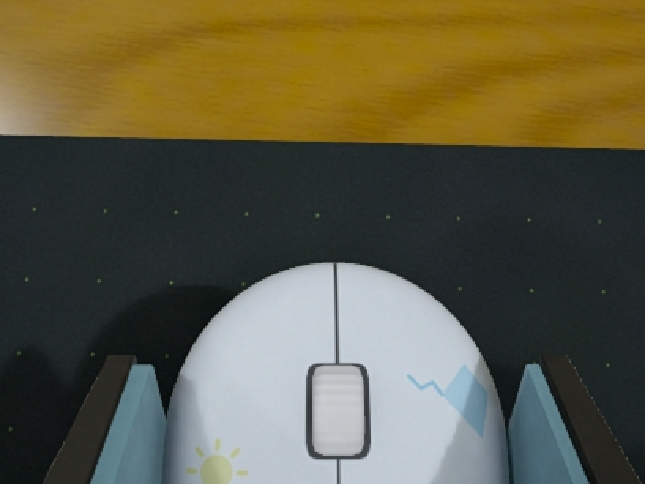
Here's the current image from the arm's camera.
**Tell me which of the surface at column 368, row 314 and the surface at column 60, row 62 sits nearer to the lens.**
surface at column 368, row 314

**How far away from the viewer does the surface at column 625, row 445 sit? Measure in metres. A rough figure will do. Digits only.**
0.15

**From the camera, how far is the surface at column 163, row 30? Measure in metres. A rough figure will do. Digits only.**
0.18

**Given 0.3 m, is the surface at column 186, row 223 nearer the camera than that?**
yes

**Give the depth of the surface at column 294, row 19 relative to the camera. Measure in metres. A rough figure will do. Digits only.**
0.18

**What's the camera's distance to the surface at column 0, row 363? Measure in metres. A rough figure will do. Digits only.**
0.16

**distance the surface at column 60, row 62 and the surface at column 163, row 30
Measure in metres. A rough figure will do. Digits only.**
0.03

